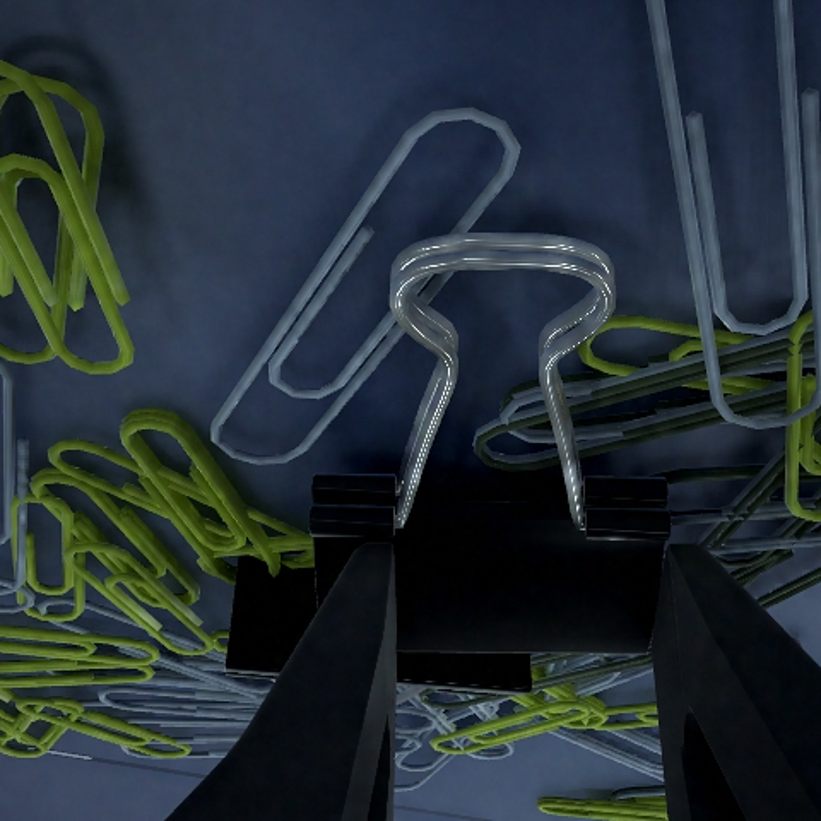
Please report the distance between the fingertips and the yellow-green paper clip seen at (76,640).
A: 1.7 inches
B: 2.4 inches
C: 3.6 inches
B
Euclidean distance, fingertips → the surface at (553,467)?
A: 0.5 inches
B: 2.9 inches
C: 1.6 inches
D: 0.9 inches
A
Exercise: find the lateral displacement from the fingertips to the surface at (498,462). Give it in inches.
left: 0.1 inches
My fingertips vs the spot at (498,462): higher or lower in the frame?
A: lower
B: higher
A
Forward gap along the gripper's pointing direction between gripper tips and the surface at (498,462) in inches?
0.2 inches
